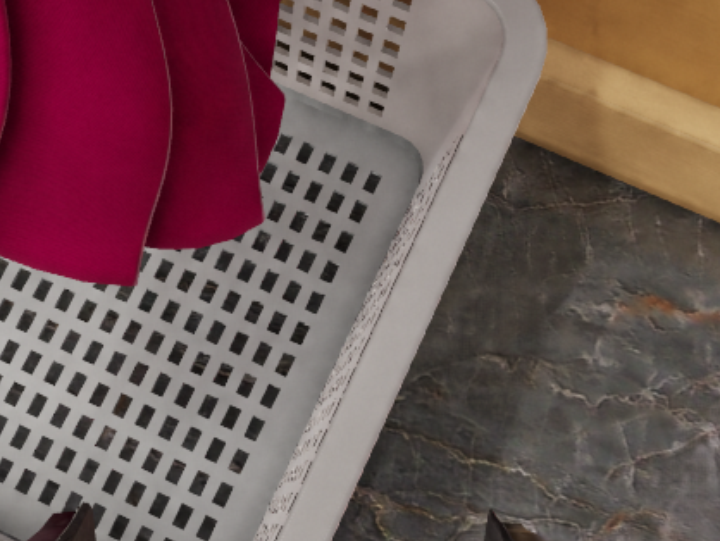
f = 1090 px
**Question:** Which way to the magenta skirt at <161, 16> from the tool tip, left or right?
A. left
B. right
**Answer:** A

**Question:** how far is the hand from pixel <540, 304> at the finger tips
A. 0.538 metres
B. 0.314 metres
C. 0.923 metres
**Answer:** B

**Question:** What distance along the pointing axis separates the jaws from the magenta skirt at <161, 16>?
A. 0.146 metres
B. 0.070 metres
**Answer:** A

